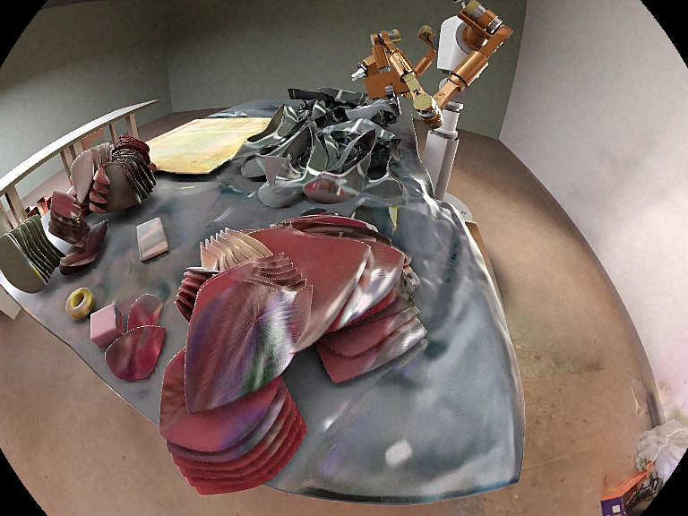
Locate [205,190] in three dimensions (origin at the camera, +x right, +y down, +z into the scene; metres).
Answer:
(-0.368, -0.180, 0.640)

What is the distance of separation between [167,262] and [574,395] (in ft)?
5.918

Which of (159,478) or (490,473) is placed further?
(159,478)

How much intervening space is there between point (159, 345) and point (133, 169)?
47.3cm

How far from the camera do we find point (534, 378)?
1041 mm

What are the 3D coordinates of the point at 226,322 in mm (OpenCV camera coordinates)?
(-121, 66, 255)

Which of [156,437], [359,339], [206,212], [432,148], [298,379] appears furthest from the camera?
[432,148]

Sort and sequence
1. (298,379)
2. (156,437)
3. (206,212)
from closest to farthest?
(298,379), (206,212), (156,437)

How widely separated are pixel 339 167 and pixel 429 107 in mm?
313

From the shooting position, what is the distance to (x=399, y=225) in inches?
22.65

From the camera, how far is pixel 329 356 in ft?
1.128

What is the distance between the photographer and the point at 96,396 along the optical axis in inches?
31.27

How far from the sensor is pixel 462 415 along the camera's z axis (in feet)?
0.987

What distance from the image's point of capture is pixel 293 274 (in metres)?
0.345

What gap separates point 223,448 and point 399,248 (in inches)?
17.40

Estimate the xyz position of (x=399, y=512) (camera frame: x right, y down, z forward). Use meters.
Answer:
(0.197, 0.913, 0.650)

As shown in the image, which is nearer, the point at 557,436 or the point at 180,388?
the point at 180,388

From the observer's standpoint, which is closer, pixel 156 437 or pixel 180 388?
pixel 180 388

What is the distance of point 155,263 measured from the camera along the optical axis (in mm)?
470

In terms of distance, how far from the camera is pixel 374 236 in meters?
0.460

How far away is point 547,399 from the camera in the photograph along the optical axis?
944 millimetres

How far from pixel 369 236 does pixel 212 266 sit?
0.852 feet

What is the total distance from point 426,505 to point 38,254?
4.557 ft
